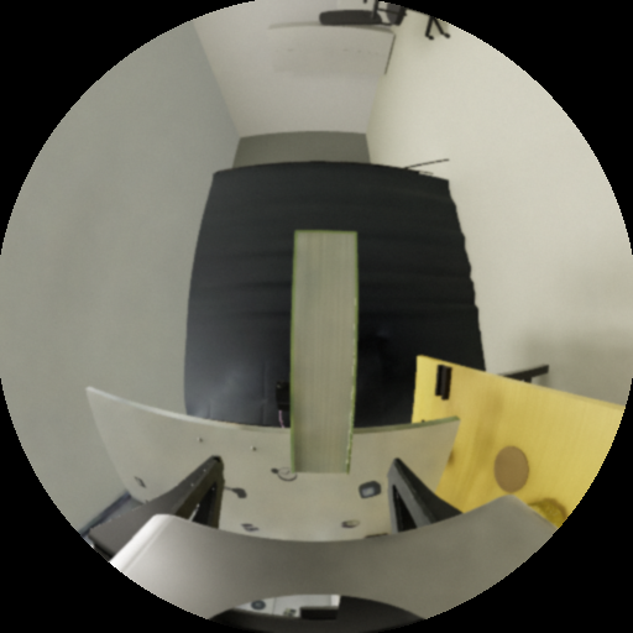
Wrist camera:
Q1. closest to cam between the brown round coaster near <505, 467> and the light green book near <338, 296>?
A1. light green book

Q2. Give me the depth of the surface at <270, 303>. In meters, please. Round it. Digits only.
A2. 1.3

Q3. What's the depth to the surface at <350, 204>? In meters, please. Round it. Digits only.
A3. 1.4

